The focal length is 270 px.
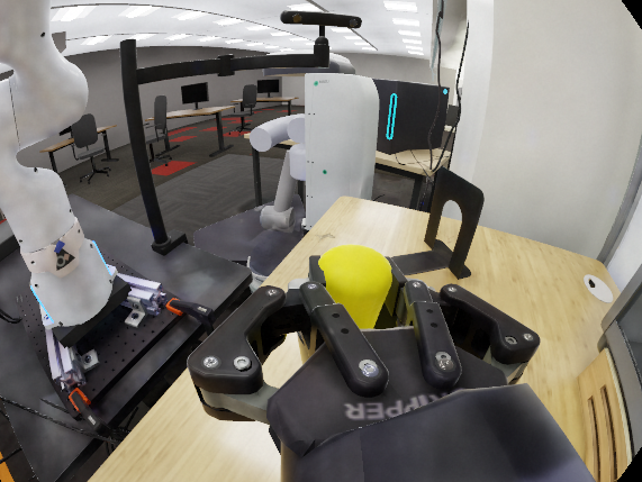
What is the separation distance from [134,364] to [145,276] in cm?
23.4

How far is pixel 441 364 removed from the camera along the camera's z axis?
7.1 cm

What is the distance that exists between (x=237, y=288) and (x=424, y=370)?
48.7cm

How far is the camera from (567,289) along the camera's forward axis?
367mm

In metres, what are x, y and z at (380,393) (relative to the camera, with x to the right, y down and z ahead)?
(0.018, 0.044, 0.068)

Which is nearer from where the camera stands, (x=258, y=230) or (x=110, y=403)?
(x=110, y=403)

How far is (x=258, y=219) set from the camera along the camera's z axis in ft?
5.501

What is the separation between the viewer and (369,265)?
0.470ft

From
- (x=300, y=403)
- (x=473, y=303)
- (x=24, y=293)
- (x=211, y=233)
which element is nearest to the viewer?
(x=300, y=403)

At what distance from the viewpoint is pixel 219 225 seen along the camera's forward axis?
161.0 cm

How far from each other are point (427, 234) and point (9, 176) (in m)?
0.669

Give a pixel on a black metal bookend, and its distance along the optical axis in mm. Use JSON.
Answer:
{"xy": [462, 194], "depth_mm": 369}

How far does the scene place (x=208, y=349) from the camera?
0.258ft

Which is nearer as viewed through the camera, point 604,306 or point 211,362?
point 211,362

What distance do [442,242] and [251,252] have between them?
3.486 ft

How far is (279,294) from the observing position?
115 millimetres

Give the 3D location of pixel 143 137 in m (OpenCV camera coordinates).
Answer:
(-0.363, -0.213, 0.442)

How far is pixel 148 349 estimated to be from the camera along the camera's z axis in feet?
1.192
